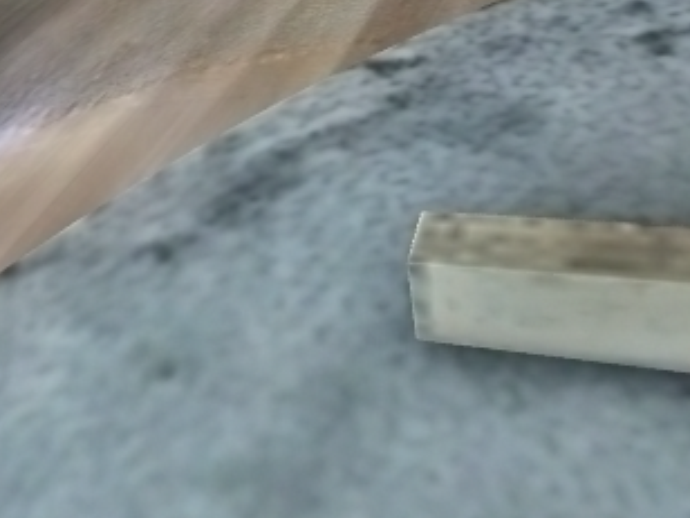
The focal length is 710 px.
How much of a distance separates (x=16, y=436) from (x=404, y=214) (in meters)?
0.107

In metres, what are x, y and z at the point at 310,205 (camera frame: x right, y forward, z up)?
(-0.010, 0.193, 0.014)

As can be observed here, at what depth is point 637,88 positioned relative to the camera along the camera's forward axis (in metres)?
0.206

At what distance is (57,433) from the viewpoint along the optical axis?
0.152 m

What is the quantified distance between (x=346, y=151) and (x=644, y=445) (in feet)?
0.370

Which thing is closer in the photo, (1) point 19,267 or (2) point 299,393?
(2) point 299,393

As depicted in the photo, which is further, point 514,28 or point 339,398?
point 514,28

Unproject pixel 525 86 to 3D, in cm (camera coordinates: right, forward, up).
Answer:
(5.2, 21.5, 5.0)

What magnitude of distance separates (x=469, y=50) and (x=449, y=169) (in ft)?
0.191

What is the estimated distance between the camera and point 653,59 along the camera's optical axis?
215 millimetres

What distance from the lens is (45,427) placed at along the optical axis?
153 mm

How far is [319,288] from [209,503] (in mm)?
58

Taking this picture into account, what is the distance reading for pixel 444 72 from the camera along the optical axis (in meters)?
0.227

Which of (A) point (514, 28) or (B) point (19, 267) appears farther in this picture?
(A) point (514, 28)

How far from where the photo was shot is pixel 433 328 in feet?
0.493

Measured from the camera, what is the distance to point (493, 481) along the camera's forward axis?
0.131 meters

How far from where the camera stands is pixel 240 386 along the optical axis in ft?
0.504
